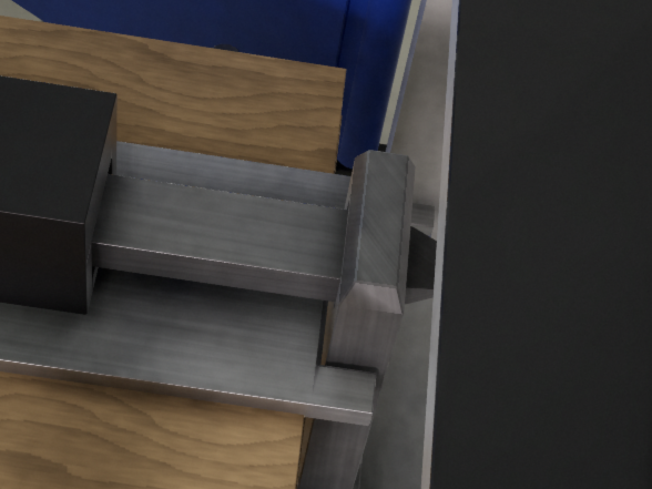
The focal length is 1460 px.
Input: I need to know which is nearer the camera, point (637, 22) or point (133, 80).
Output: point (637, 22)
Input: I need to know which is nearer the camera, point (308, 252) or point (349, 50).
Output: point (308, 252)
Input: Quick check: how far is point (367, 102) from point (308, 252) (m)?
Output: 0.10 m
